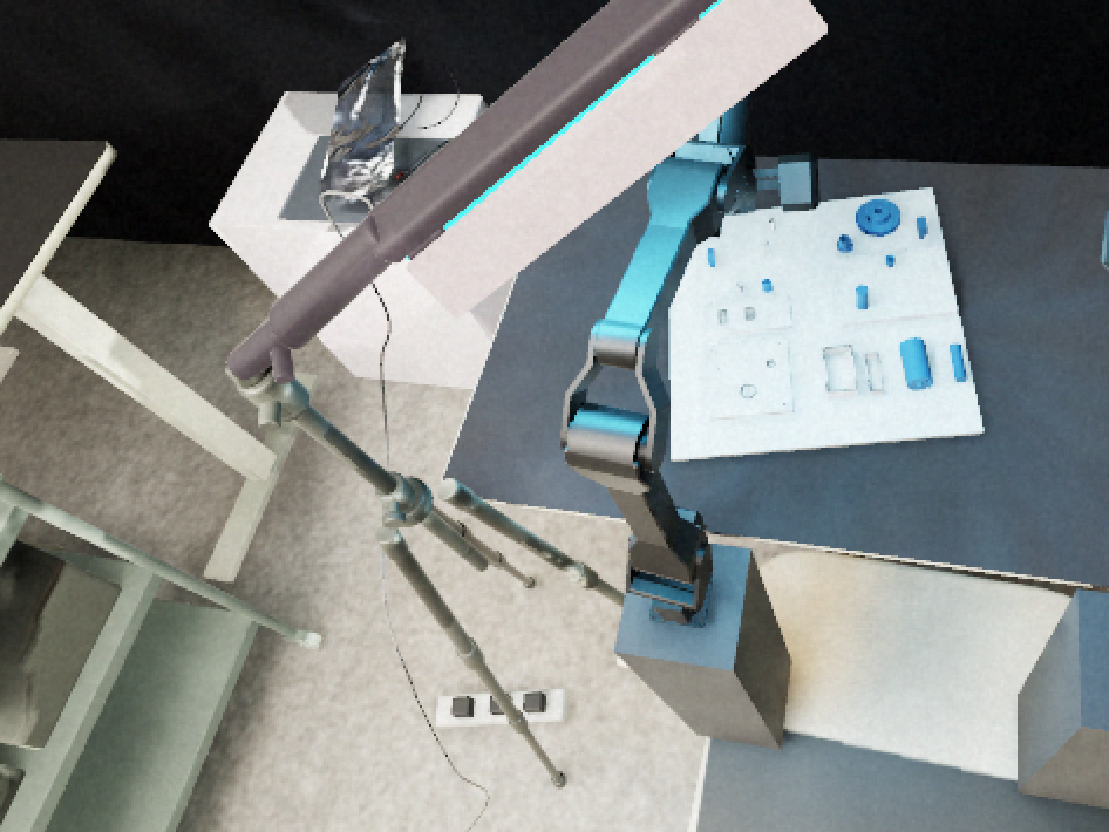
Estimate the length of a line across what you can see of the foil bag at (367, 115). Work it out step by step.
Actual size ≈ 13.3 cm
Opposite edges: (335, 109), (400, 122)
Apparent size = √((400 - 335)² + (122 - 109)²) = 66 px
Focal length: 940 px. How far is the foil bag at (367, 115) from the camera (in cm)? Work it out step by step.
Depth = focal length × actual size / apparent size = 940 × 13.3 / 66 = 189.4 cm
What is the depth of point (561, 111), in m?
0.65
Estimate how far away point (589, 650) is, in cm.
195.8
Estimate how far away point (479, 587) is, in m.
2.08
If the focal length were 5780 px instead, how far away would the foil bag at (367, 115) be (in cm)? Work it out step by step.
Depth = focal length × actual size / apparent size = 5780 × 13.3 / 66 = 1164.8 cm
